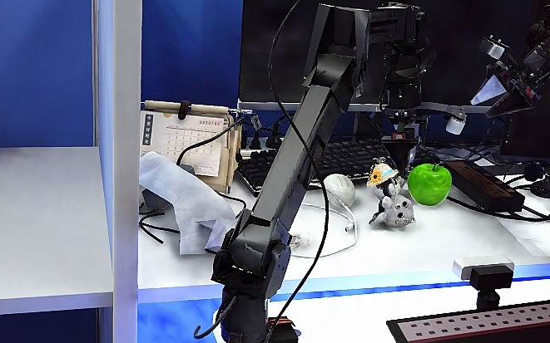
* **the spot at (327, 172) camera range:** 4.5 feet
* **depth of the white crumpled sheet near (182, 191):** 3.9 feet
* **depth at the spot at (497, 182):** 4.6 feet
* **distance from camera to the black cable near (471, 208):** 4.4 feet
* **the green apple near (423, 183) depth (from camera):** 4.4 feet
* **depth to the spot at (292, 335):** 2.9 feet
* **the green apple near (423, 183) distance from the black cable near (471, 208):** 0.4 feet
